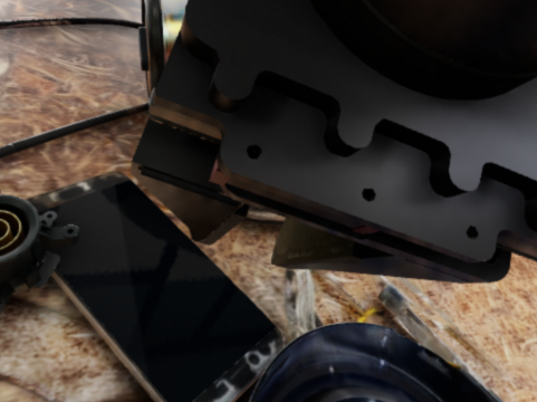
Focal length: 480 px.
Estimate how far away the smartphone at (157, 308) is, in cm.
25.0
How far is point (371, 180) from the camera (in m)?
0.079
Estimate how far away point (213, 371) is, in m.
0.218
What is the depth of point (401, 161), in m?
0.081
